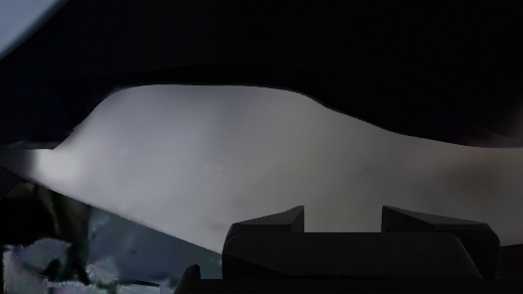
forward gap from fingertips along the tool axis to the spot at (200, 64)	3 inches
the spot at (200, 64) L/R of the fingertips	left
